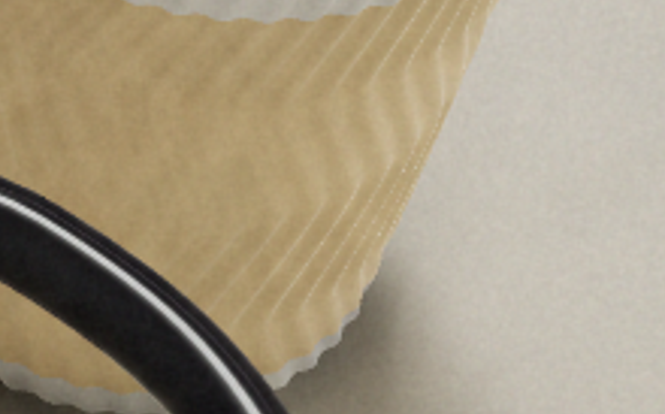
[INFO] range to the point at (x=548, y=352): 540 mm
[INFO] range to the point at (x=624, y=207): 555 mm
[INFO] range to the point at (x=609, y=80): 567 mm
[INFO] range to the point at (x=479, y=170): 555 mm
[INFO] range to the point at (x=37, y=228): 346 mm
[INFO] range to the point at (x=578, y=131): 561 mm
